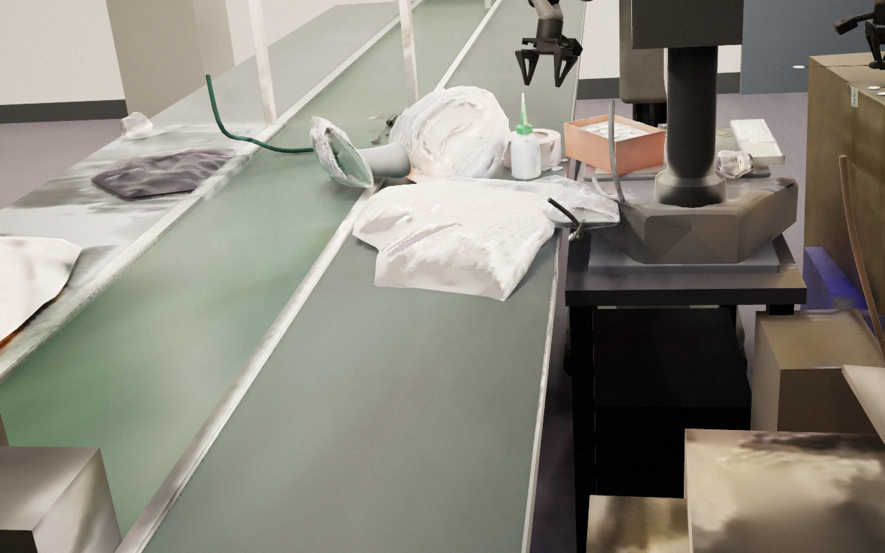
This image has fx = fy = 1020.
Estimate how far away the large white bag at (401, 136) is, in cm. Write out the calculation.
Physical size ≈ 41.6 cm
Endpoints: (311, 143), (509, 129)
Size in pixels = √((509 - 311)² + (143 - 129)²) = 198 px
Distance from the camera = focal length × physical size / size in pixels = 1020 × 41.6 / 198 = 214.3 cm
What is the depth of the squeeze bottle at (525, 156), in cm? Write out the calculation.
Physical size ≈ 9.4 cm
Endpoints: (524, 134), (526, 178)
Size in pixels = √((526 - 524)² + (178 - 134)²) = 44 px
Distance from the camera = focal length × physical size / size in pixels = 1020 × 9.4 / 44 = 217.9 cm
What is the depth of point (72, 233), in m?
2.055
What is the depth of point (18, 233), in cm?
207.7
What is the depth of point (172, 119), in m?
2.942
